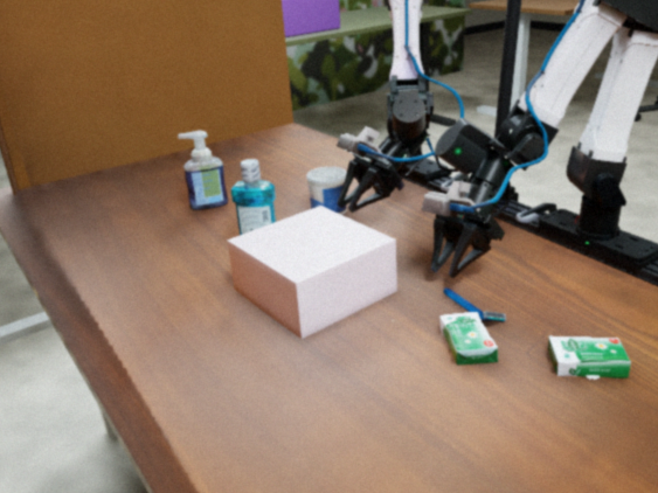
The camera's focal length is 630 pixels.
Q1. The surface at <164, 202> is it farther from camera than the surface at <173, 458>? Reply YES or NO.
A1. YES

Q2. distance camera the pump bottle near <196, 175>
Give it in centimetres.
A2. 129.9 cm

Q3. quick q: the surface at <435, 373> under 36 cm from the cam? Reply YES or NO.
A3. NO

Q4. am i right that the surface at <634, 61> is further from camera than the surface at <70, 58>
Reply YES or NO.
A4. NO

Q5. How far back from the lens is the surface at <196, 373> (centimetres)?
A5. 84.8 cm

